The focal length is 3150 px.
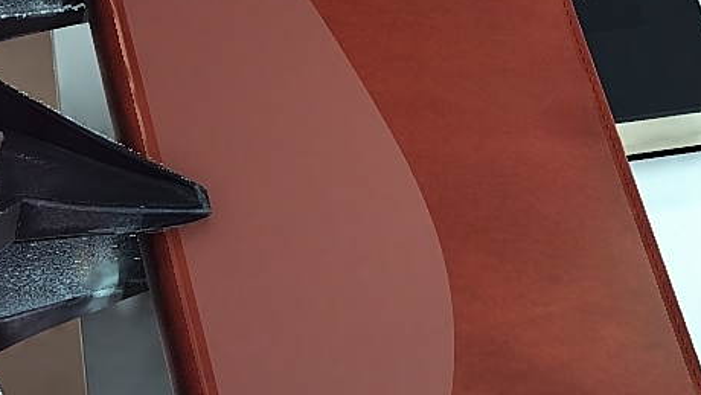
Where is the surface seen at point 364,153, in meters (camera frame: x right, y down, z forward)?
(0.004, -0.013, 0.904)

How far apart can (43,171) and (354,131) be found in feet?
0.321

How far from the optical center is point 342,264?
87.5 centimetres

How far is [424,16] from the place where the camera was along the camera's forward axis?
94.5 centimetres

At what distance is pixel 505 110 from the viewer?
0.928 m

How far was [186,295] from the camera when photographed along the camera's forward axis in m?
0.855

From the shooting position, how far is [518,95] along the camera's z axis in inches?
36.74

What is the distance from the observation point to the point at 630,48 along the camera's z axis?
1.027m

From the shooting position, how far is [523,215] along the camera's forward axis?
2.962 ft

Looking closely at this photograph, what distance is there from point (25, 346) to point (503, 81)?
986 millimetres

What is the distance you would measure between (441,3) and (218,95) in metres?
0.084

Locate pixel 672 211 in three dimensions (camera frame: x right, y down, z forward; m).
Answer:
(0.104, 0.004, 1.018)

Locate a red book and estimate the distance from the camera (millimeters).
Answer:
[445,192], 902 millimeters

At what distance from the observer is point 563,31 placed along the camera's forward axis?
95.5 centimetres

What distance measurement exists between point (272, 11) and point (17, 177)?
113mm
